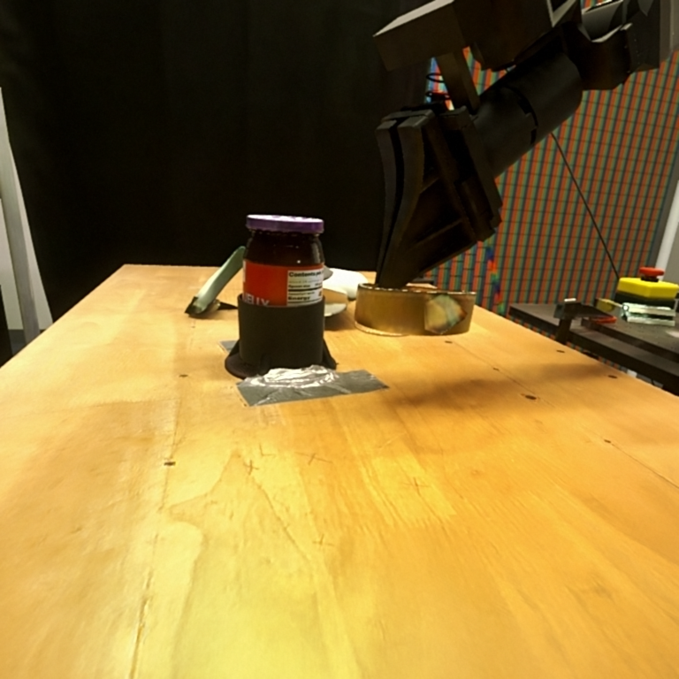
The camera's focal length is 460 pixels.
1. does the jar at (274, 281) exceed 6.4 inches in distance from the camera
yes
2. i need the depth for the white headset at (231, 267)
I need it in inches.
around 22.7 inches
3. Taking depth into account, what's the distance between the white headset at (231, 267) and the spot at pixel (185, 233) in inches?
around 18.0 inches
4. What is the depth value of the spot at pixel (412, 219) in inches?
around 13.3 inches
